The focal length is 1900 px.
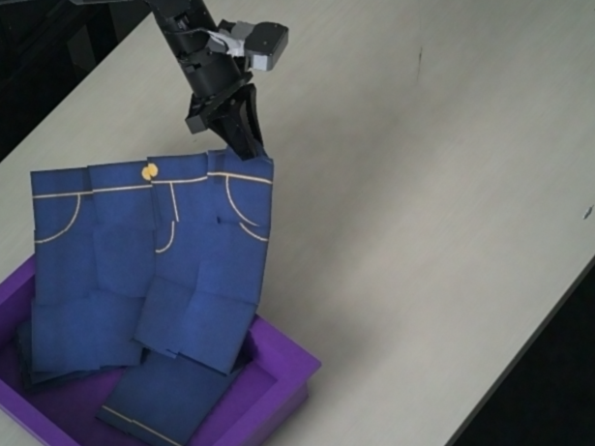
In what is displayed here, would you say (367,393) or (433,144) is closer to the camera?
(367,393)

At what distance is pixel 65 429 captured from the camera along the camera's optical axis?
2220mm

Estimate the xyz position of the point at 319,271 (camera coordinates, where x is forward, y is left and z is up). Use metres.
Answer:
(2.321, -0.027, -0.059)

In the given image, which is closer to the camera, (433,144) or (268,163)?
(268,163)

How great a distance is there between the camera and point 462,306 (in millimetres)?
2277

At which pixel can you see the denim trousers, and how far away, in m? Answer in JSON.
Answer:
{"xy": [203, 224], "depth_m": 2.210}

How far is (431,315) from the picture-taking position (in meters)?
2.273

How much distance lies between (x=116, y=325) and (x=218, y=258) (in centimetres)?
15.6

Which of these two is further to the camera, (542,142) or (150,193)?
(542,142)

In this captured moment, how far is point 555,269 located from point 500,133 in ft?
0.703

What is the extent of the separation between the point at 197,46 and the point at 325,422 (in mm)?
462

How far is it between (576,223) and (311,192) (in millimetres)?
332

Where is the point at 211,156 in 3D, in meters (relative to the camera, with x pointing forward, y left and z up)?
(2.178, 0.098, 0.076)

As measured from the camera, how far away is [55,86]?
9.618 feet

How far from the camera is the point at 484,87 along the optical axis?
246.0cm

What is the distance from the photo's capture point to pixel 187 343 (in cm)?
219.7

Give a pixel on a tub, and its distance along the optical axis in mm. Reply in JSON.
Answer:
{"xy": [78, 435], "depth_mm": 2214}

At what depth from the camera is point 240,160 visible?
7.138 feet

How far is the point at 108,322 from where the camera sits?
2259 millimetres
